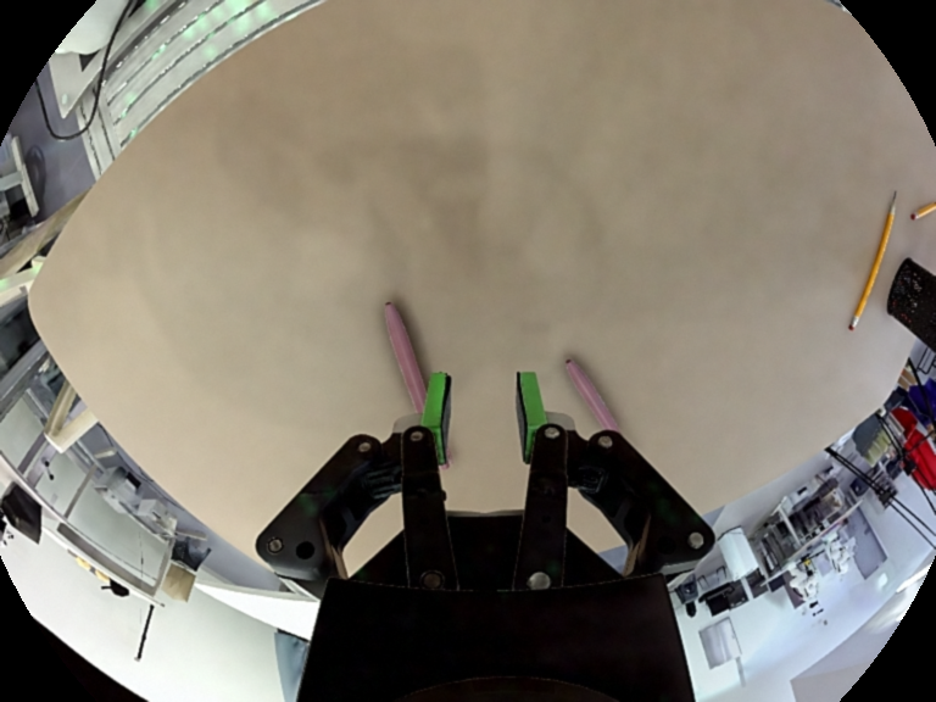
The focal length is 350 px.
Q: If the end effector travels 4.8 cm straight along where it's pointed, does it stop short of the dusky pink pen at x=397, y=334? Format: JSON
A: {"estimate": false}
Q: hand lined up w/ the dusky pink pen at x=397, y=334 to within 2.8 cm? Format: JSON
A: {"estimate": false}
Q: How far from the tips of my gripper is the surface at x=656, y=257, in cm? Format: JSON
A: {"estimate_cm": 12.7}
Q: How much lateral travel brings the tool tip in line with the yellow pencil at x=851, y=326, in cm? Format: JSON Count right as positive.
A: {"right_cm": 40.0}
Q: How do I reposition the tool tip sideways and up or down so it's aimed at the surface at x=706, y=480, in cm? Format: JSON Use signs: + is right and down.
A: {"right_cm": 27.6, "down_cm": 20.4}
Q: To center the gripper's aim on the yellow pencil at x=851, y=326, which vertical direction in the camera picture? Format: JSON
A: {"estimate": "up"}
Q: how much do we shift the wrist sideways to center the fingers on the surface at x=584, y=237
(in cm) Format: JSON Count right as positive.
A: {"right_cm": 5.3}
